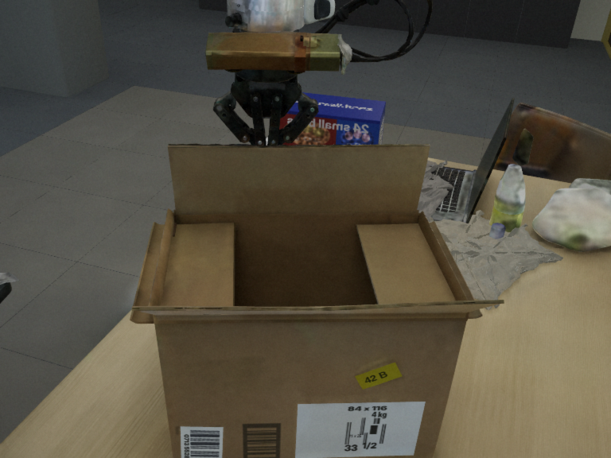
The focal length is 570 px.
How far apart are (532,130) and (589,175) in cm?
24.6

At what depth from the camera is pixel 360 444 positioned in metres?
0.712

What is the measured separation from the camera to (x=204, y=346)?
2.005 feet

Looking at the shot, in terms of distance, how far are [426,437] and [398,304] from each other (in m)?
0.294

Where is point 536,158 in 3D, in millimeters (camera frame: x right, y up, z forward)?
(769, 234, 1908)

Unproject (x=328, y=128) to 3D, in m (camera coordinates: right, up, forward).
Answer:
(0.049, 0.220, 1.252)

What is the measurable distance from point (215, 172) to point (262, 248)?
132mm

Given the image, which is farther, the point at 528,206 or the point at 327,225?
the point at 528,206

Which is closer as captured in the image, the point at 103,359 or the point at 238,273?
the point at 238,273

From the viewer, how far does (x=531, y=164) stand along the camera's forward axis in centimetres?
192.1

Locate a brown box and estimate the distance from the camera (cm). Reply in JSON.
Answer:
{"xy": [317, 326], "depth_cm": 60.5}

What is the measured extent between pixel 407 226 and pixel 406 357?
202mm

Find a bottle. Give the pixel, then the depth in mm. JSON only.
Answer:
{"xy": [508, 203], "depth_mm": 1170}

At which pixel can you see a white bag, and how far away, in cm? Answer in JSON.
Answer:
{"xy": [585, 213], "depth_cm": 120.1}

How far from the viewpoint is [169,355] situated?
2.020 ft

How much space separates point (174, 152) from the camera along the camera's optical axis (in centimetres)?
70.5

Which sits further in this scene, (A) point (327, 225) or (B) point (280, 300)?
(B) point (280, 300)

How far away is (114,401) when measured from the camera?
81.7 cm

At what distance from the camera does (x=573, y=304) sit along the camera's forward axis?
103.5 cm

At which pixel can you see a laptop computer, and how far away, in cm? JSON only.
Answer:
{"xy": [465, 184], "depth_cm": 139.3}

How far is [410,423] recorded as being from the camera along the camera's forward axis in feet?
2.280
